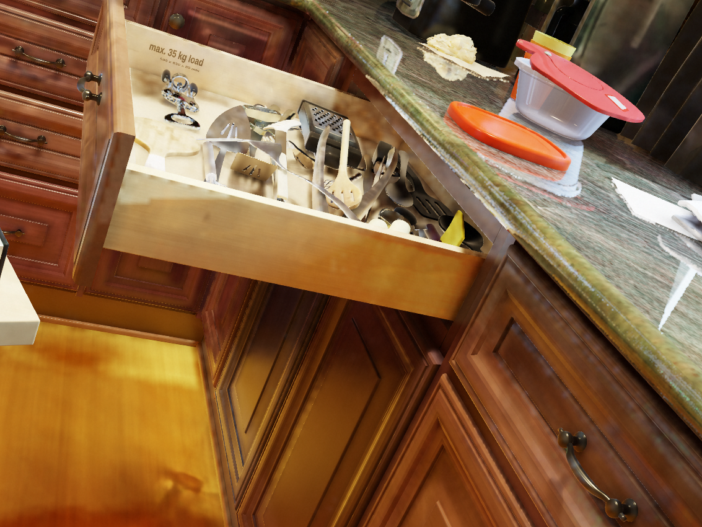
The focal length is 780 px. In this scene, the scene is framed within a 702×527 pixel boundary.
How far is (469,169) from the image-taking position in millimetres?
861

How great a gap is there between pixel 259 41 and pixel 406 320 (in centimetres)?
89.2

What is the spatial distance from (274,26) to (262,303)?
22.73 inches

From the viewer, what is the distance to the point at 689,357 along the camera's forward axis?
0.569 m

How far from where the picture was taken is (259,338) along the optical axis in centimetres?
146.8

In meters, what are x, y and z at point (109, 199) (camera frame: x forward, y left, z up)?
(0.687, 0.212, 0.056)

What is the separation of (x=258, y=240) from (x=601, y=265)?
1.092 ft

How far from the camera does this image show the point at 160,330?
1.956 m

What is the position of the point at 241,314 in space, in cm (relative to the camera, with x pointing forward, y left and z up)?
(161.0, 22.5, -10.4)

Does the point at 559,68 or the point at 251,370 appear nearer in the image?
the point at 559,68

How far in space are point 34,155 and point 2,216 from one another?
0.512 ft

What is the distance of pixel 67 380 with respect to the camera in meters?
1.706

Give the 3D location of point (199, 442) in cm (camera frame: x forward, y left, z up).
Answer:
(169.1, 32.7, -38.6)

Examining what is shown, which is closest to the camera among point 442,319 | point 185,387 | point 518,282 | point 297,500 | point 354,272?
point 518,282

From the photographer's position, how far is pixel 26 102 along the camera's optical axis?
1.564 metres

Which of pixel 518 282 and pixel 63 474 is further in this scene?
pixel 63 474

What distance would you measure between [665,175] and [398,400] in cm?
66.2

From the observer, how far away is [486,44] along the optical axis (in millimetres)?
1671

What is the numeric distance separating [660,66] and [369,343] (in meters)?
0.813

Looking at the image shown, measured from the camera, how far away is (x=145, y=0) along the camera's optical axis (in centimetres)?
152.3

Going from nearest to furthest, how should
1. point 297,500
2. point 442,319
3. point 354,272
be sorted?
point 354,272 → point 442,319 → point 297,500

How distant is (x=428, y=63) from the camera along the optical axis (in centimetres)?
137.8

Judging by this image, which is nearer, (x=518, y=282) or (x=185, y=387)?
(x=518, y=282)
